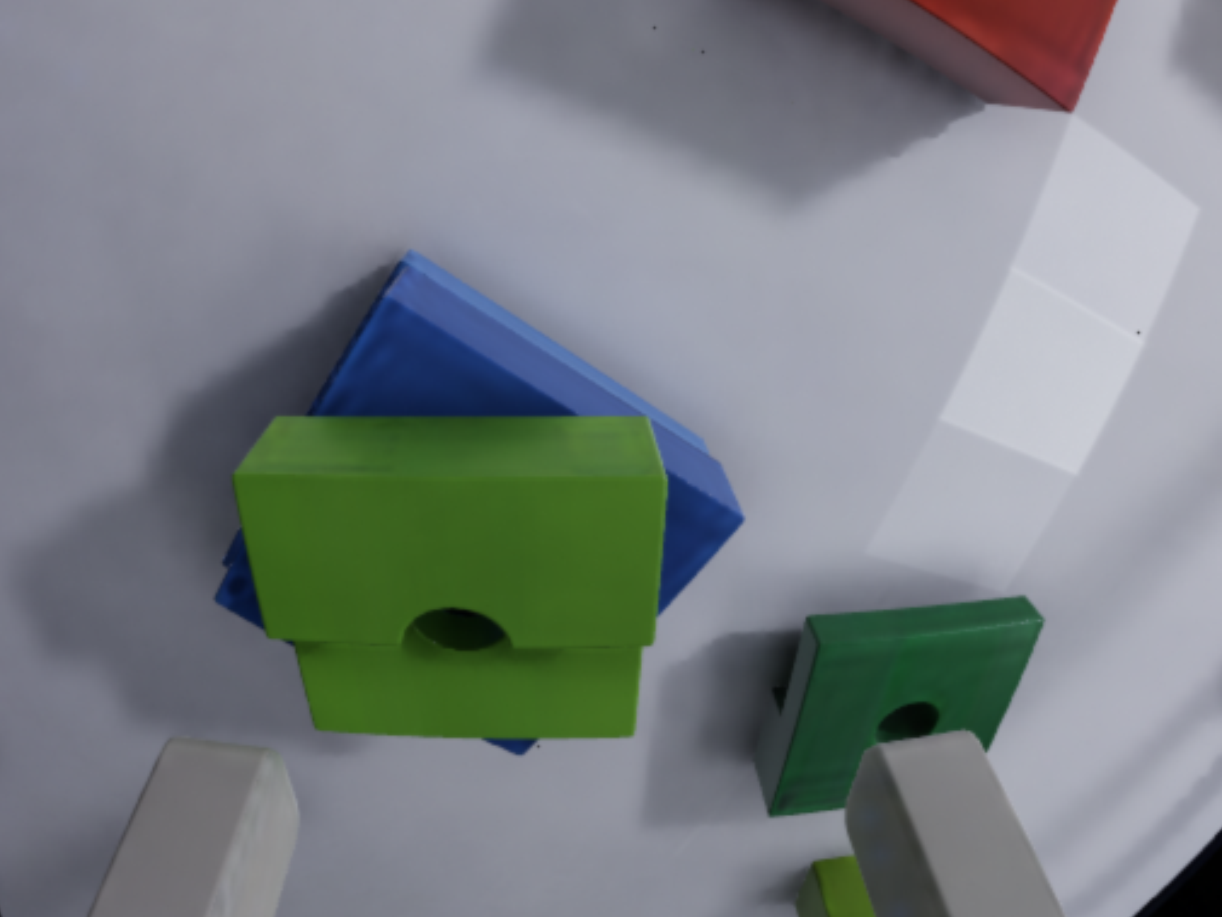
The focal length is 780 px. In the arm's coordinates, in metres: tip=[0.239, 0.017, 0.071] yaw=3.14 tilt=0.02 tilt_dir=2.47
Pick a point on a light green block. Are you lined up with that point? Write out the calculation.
Light green block: pixel (545, 502)
Going straight down, the gripper lands at: (568, 647)
Offset right in the image ≈ -0.003 m
Offset up in the image ≈ 0.034 m
Image right, in the arm's axes = (cos(yaw), sin(yaw)) = (cos(3.14), sin(3.14)) = (-1.000, 0.002)
Image up, in the arm's axes = (-sin(yaw), cos(yaw)) = (-0.002, -1.000)
Move = offset right × image right + offset up × image up = -0.003 × (-1.000, 0.002) + 0.034 × (-0.002, -1.000) = (0.003, -0.034) m
Goal = tip + move = (0.239, 0.017) + (0.003, -0.034) = (0.242, -0.017) m
Length of the move = √(0.003² + (-0.034)²) = 0.034 m
Lined up (within 0.02 m)? 0.034 ≥ 0.02, so no
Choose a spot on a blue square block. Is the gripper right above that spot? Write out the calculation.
Blue square block: pixel (434, 373)
Going straight down, the gripper lands at: (568, 647)
Offset right in the image ≈ -0.020 m
Offset up in the image ≈ 0.044 m
Image right, in the arm's axes = (cos(yaw), sin(yaw)) = (cos(3.14), sin(3.14)) = (-1.000, 0.002)
Image up, in the arm's axes = (-sin(yaw), cos(yaw)) = (-0.002, -1.000)
Move = offset right × image right + offset up × image up = -0.020 × (-1.000, 0.002) + 0.044 × (-0.002, -1.000) = (0.020, -0.044) m
Goal = tip + move = (0.239, 0.017) + (0.020, -0.044) = (0.259, -0.027) m
Length of the move = √(0.020² + (-0.044)²) = 0.048 m
Lined up (within 0.02 m)? 0.048 ≥ 0.02, so no
